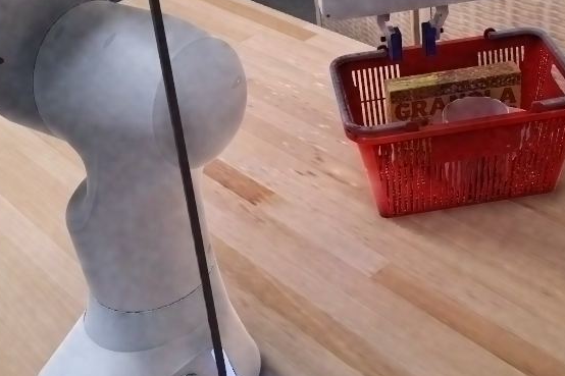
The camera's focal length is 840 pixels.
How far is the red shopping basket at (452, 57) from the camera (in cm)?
106.8
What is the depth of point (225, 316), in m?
0.755
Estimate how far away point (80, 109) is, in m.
0.566
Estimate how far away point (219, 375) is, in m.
0.598
